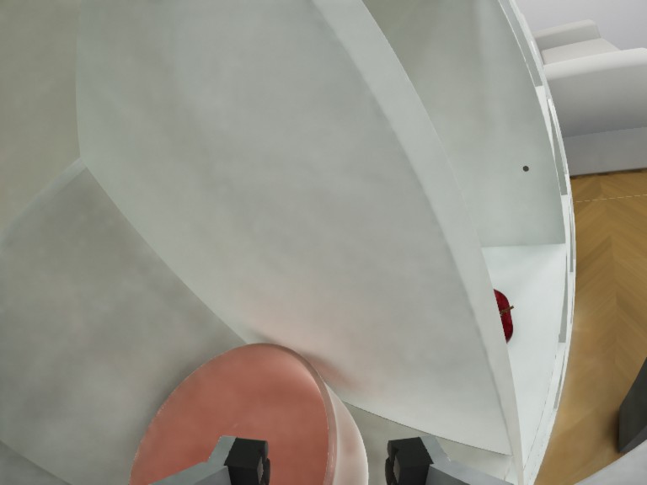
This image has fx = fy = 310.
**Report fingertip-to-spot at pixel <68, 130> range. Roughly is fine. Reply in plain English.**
Roughly 0.18 meters.

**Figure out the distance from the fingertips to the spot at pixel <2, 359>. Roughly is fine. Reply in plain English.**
0.20 meters in a straight line.

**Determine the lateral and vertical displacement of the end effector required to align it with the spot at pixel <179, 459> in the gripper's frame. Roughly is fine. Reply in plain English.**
Shift it 0.10 meters left and 0.07 meters down.

